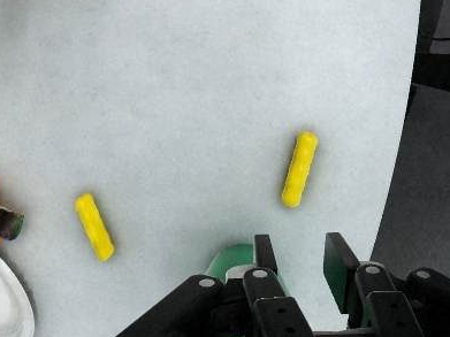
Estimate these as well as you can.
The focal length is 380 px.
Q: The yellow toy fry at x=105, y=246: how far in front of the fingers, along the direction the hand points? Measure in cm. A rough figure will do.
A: 9 centimetres
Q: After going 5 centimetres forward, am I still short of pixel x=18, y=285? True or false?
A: True
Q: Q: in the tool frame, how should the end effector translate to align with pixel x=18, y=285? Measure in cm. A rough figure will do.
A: Left by 21 centimetres, down by 8 centimetres
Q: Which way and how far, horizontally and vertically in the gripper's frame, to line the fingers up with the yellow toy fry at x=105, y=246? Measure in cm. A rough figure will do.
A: Left by 12 centimetres, down by 4 centimetres
